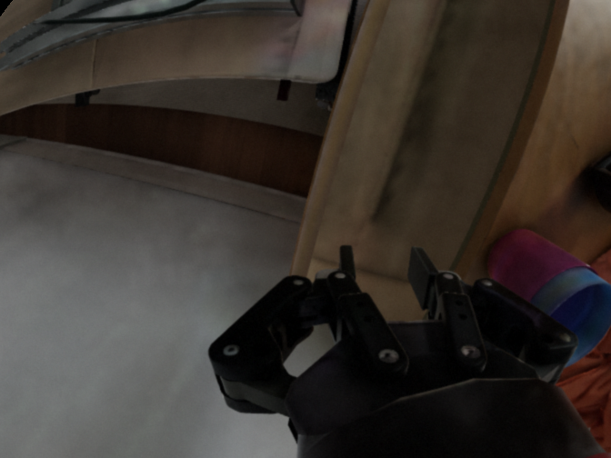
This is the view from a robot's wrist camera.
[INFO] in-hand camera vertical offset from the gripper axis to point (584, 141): Up: 3.7in.
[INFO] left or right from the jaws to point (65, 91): Left.
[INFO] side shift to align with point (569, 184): Right: 7.0in.
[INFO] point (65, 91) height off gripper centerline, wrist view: Up: 6.7in.
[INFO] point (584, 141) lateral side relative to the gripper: Right.
